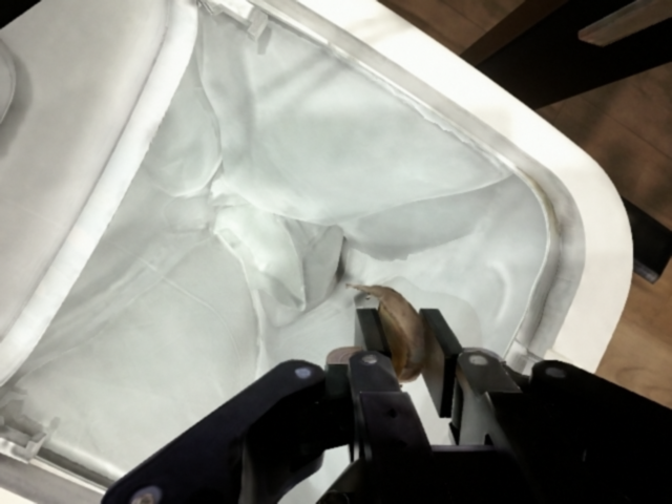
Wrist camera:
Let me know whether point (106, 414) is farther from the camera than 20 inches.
No

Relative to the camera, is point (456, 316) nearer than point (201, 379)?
No

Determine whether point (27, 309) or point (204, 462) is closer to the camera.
point (204, 462)

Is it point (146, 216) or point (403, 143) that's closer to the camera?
point (403, 143)

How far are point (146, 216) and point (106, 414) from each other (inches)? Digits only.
9.8

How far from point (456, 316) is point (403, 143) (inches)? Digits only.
6.4

